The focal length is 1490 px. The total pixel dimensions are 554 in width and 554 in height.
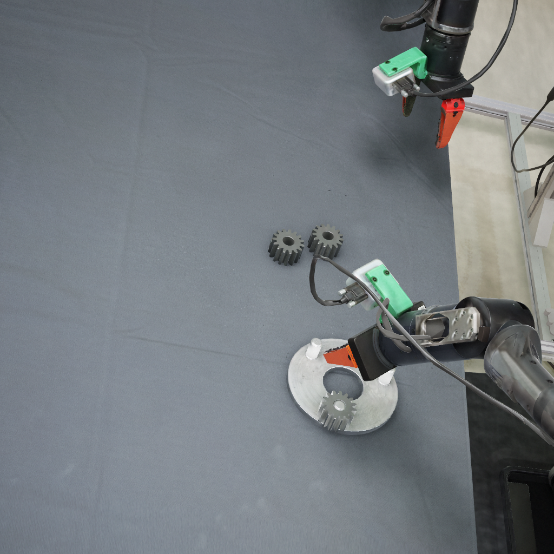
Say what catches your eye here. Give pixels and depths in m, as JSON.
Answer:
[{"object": "silver gear", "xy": [331, 238], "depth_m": 1.926}]

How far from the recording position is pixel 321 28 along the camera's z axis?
7.327 feet

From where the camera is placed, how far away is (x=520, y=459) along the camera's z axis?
254.8cm

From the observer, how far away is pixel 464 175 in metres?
3.468

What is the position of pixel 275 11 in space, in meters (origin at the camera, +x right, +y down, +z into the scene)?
(-0.003, -0.398, 2.233)

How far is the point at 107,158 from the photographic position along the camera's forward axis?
6.383ft

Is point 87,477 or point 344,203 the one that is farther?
point 344,203

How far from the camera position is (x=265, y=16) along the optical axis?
222.0 cm

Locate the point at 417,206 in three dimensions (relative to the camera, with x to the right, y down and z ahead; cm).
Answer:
(19.2, -9.6, 203.1)

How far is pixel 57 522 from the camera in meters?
1.576

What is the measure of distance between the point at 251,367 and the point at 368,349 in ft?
0.742

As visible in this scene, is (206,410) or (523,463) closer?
(206,410)

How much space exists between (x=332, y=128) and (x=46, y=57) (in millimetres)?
409

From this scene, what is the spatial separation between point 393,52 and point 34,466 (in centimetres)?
93.7

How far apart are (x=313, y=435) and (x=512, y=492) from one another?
860mm

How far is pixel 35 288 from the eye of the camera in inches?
69.90

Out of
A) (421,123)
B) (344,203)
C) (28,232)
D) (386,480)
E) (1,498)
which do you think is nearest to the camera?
(1,498)

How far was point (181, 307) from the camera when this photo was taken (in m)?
1.812
